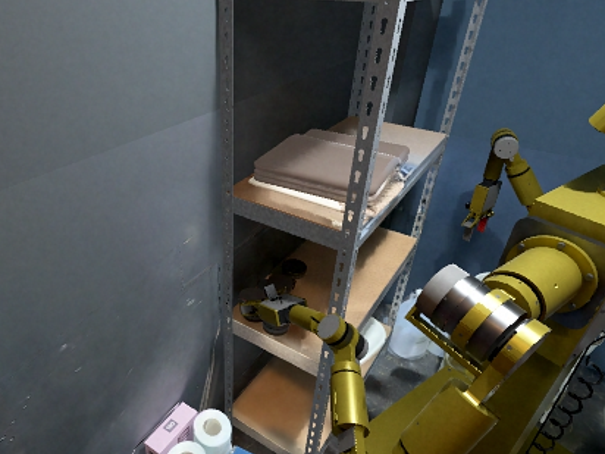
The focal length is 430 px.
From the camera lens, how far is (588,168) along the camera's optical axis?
170.2 centimetres

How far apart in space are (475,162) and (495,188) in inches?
13.91

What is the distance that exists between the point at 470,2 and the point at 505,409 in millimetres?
1295

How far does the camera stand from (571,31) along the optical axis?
1551 millimetres

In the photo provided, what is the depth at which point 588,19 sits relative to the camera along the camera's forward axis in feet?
5.002

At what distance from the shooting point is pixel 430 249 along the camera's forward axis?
2088 mm

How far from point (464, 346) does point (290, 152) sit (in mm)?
640

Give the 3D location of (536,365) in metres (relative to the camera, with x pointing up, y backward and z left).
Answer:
(-0.305, -1.018, -0.504)

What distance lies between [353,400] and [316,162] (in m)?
0.551

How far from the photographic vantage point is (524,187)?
4.692ft

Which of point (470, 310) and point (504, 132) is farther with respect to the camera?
point (504, 132)

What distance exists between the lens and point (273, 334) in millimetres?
1185

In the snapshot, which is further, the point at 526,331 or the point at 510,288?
the point at 510,288

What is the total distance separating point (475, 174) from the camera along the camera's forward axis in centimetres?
186.9

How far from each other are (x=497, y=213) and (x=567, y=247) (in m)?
1.172

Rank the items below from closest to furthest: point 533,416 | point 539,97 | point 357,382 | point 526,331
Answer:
point 526,331, point 357,382, point 533,416, point 539,97

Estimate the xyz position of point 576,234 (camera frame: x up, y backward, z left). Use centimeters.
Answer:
(-1.5, -78.4, -44.1)

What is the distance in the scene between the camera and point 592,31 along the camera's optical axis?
153.2 centimetres

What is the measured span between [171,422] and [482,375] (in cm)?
81.0

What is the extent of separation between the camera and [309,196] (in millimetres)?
1025

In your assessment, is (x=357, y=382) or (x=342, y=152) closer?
(x=357, y=382)

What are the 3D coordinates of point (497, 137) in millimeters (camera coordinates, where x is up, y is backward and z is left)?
(263, -1406, -568)

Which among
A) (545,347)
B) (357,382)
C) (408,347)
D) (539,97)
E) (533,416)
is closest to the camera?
(357,382)
